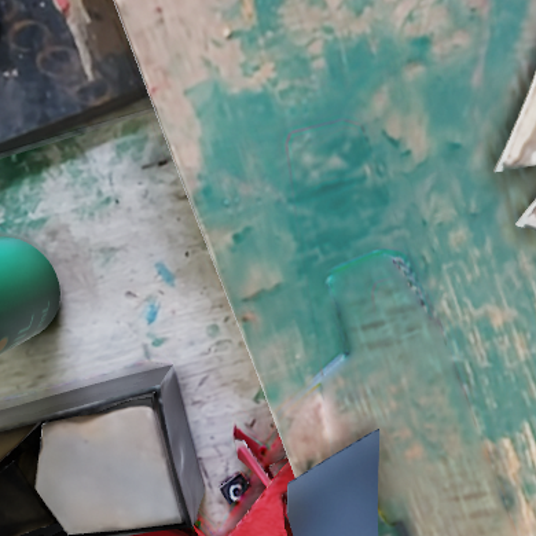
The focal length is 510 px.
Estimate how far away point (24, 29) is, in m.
0.230
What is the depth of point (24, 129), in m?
0.236
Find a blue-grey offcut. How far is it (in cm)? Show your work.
Pixel: (349, 502)
Edges: (288, 517), (377, 515)
Apparent size = √((377 - 288)² + (517 - 515)²) = 89 px
True size ≈ 3.7 cm
Distance from the camera = focal length × true size / apparent size = 510 × 3.7 / 89 = 21.2 cm
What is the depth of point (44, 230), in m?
0.254
